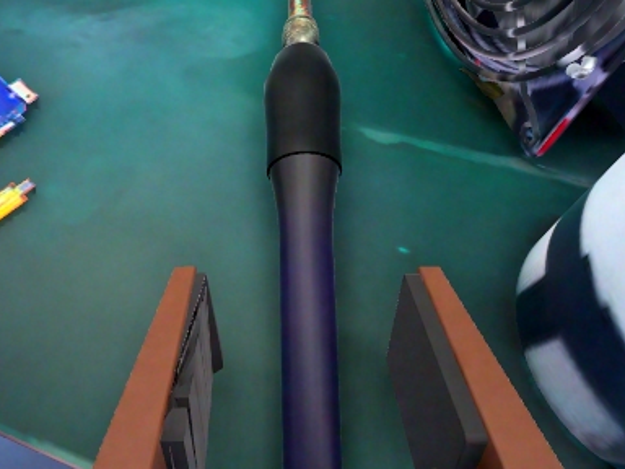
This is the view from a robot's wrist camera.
How far away from the viewer does pixel (x=135, y=368) sit, in cm? Say it as you would aloud.
Seven centimetres
What distance is pixel (x=594, y=176) from the camera at, in cm? Say it as you would aloud.
Fifteen centimetres
how far away is pixel (x=594, y=176) from the black soldering iron at (x=305, y=407)
Measure in cm. Say it as you would aloud.
Twelve centimetres
32 centimetres — is pixel (x=161, y=139) closer than that to the camera?
Yes
From the camera, how far is pixel (x=270, y=38), in cm? Say it as you would aloud.
Seventeen centimetres
